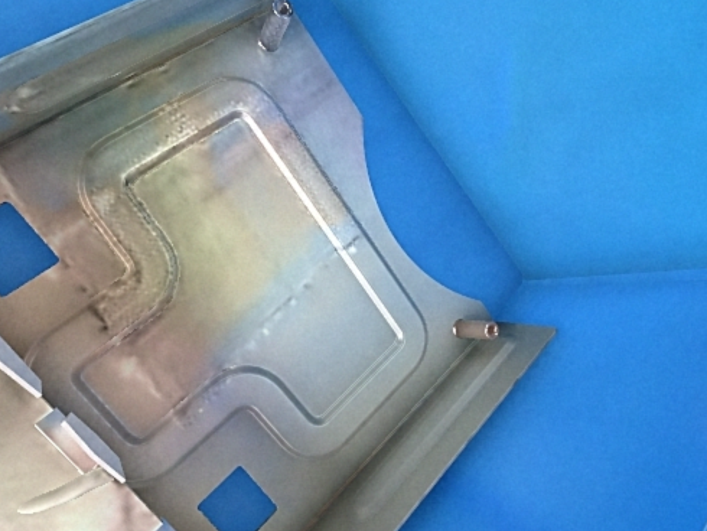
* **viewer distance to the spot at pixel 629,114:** 9.4 centimetres
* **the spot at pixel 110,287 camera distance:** 8.3 centimetres
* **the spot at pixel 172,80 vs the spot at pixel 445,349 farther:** the spot at pixel 445,349
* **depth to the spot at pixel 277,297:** 10.0 centimetres
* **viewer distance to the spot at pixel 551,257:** 13.0 centimetres
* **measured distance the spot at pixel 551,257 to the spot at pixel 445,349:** 4.3 centimetres
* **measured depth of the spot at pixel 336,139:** 11.3 centimetres
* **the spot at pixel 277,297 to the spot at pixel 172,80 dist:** 5.6 centimetres
